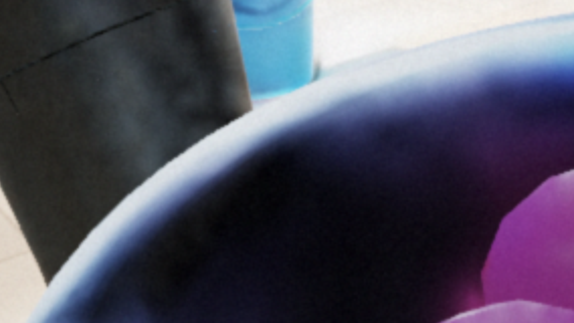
Operator: Determine whether the spot at pixel [425, 229] is positioned farther from the camera than the spot at pixel [98, 130]. (yes/no)
Robot: No.
Operator: Determine whether the spot at pixel [231, 273] is positioned farther from the camera than the spot at pixel [443, 291]. (yes/no)
Robot: No.
Operator: Determine whether the spot at pixel [81, 1] is positioned farther from the camera than the spot at pixel [465, 186]. (yes/no)
Robot: Yes.
